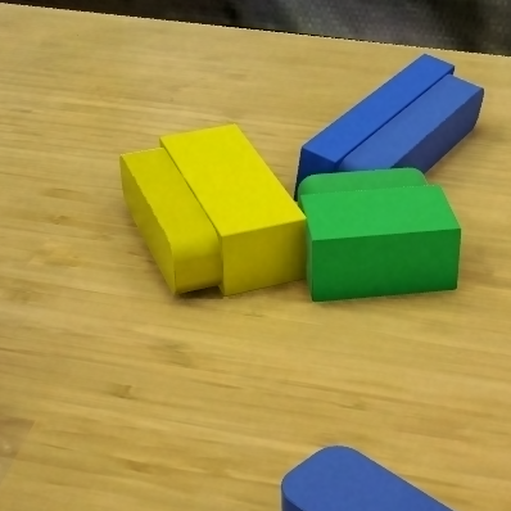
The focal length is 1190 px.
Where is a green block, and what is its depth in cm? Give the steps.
Position in the image: (412, 229)
Edge pixels: (305, 239), (459, 225)
Apparent size = sqrt((459 - 305)^2 + (239 - 225)^2) = 155 px
Real size ≈ 6.5 cm
Depth = focal length * real size / apparent size = 1190 * 6.5 / 155 = 49.9 cm
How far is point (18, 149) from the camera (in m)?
0.617
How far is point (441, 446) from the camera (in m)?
0.433
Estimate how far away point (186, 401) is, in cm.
45.1
